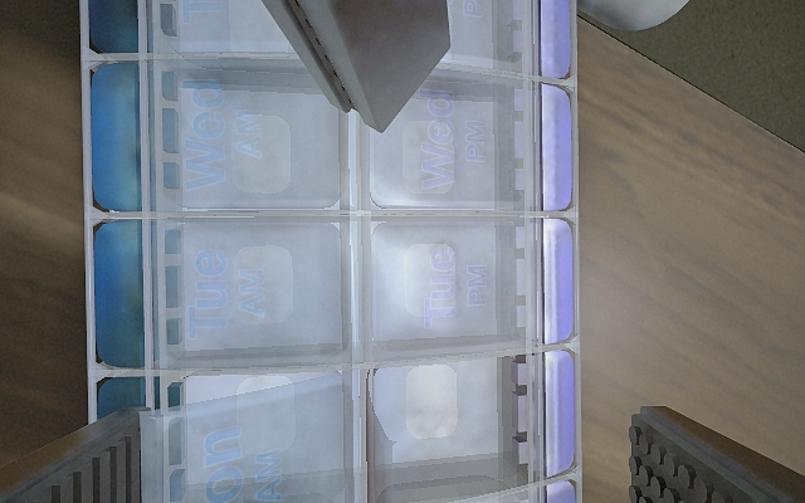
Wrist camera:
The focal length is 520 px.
- What is the current distance between the fingertips and the spot at x=618, y=467? I need it in centimeters.
- 8.3 cm
- Compared with the jaws, is the spot at x=84, y=406 on the left or the right?
- left
- to get to the spot at x=678, y=135, which way does the gripper go and how far on each axis
I need it in centimeters.
- 8.3 cm to the right, 7.4 cm up, 5.0 cm forward
